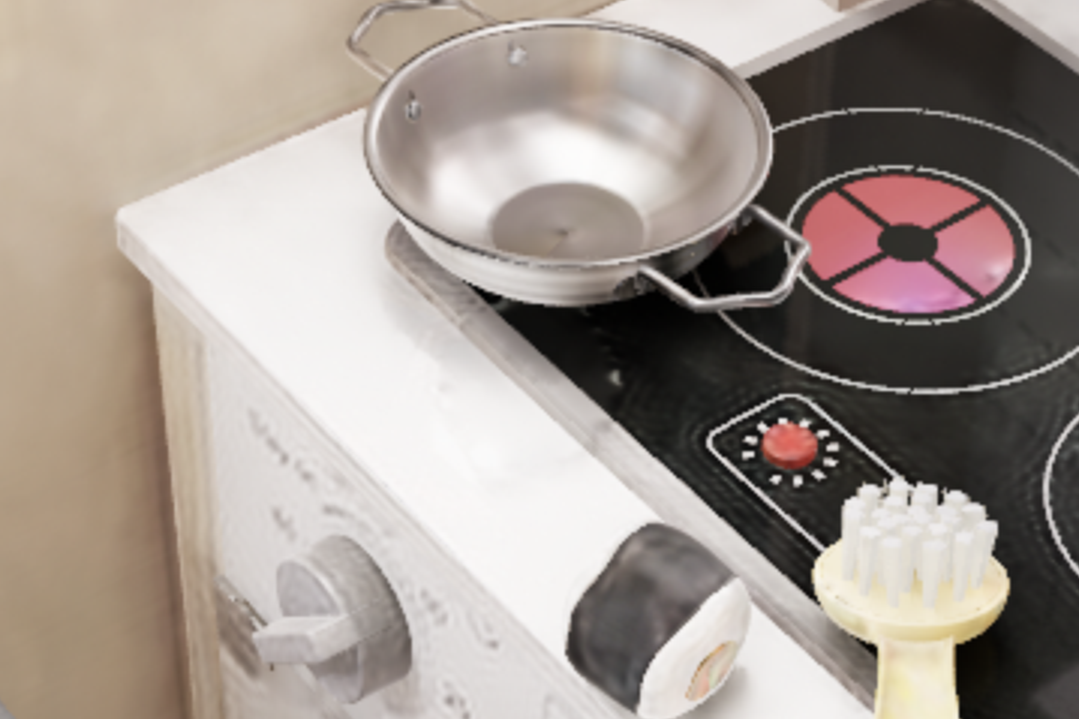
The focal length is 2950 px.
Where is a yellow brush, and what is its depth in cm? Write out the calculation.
Position in the image: (945, 573)
Edge pixels: (821, 603), (1003, 603)
Size in pixels = 1003 − 821 = 182 px
Physical size ≈ 3.7 cm
Distance = focal length × physical size / size in pixels = 2950 × 3.7 / 182 = 60.0 cm
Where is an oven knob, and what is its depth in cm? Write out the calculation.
Position in the image: (323, 588)
Edge pixels: (292, 553), (364, 697)
Size in pixels = √((364 − 292)² + (697 − 553)²) = 161 px
Physical size ≈ 3.7 cm
Distance = focal length × physical size / size in pixels = 2950 × 3.7 / 161 = 67.8 cm
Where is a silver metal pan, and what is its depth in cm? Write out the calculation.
Position in the image: (536, 178)
Edge pixels: (363, 129), (756, 189)
Size in pixels = √((756 − 363)² + (189 − 129)²) = 398 px
Physical size ≈ 9.4 cm
Distance = focal length × physical size / size in pixels = 2950 × 9.4 / 398 = 69.7 cm
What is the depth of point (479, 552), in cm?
63.4
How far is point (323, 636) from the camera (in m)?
0.676
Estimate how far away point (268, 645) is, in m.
0.698
